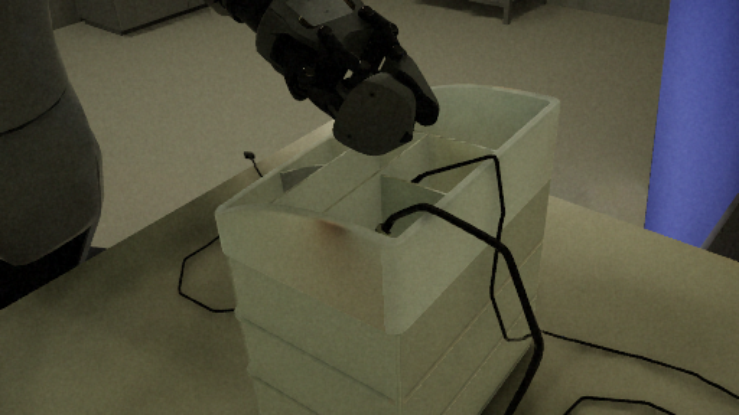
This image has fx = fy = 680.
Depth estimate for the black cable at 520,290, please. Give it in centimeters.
I'd say 36.6 cm.
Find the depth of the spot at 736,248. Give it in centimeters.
197.7 cm or so.
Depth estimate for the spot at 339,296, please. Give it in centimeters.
43.2 cm or so.
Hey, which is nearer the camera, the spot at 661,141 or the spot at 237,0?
Pretty sure it's the spot at 237,0.
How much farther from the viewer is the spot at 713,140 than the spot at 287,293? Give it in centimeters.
Something like 120.3 cm.
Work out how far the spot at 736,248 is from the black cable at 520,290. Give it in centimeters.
Roughly 189.3 cm in a straight line.
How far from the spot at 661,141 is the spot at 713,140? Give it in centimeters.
Around 42.7 cm.
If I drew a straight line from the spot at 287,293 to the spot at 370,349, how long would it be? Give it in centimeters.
About 7.2 cm apart.
